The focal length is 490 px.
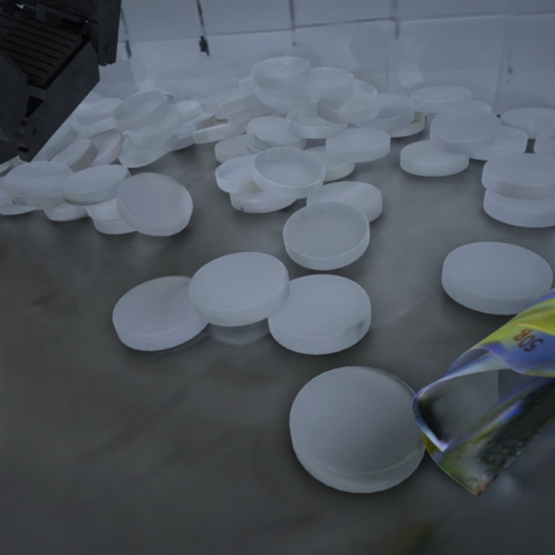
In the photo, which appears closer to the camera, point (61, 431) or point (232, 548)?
point (232, 548)

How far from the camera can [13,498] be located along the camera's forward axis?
18.6cm

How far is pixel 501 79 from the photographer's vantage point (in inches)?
17.29

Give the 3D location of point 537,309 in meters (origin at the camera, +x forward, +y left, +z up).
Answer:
(0.176, -0.094, -0.012)

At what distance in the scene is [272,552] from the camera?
0.16 meters

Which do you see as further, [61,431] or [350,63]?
[350,63]

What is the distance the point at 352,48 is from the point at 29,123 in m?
0.39

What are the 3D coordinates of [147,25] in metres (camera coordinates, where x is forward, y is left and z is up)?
(0.530, 0.142, 0.274)

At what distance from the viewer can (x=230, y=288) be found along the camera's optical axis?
245 mm

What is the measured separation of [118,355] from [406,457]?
0.486 ft

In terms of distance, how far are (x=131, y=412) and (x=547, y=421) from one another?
0.17 meters

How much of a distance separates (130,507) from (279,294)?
11.2 centimetres

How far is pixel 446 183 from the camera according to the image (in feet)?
1.17

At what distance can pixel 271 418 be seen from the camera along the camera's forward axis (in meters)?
0.20

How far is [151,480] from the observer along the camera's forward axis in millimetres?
185

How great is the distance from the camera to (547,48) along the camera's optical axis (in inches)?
16.25

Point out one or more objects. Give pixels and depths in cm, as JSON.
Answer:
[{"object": "bare lid", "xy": [339, 444], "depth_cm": 17.5}, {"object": "loose round lid", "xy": [478, 132], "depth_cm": 36.8}]
